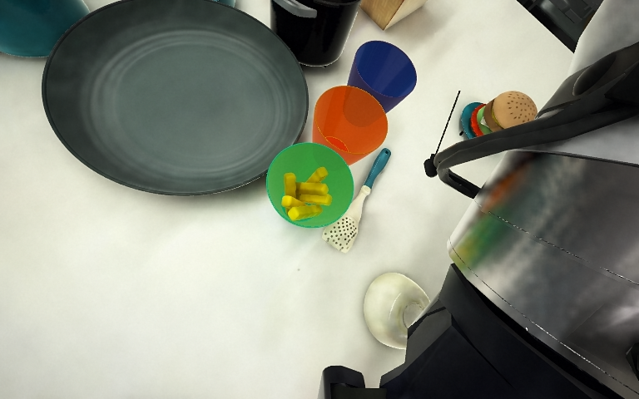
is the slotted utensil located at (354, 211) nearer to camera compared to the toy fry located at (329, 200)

No.

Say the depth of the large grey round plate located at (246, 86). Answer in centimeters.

26.0

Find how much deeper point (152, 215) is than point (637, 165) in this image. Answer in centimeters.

16.4

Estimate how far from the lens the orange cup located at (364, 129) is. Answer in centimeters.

24.1

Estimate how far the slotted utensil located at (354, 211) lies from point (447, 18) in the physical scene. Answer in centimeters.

46.9

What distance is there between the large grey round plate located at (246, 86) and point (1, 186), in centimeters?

25.4

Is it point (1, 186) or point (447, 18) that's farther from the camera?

point (447, 18)

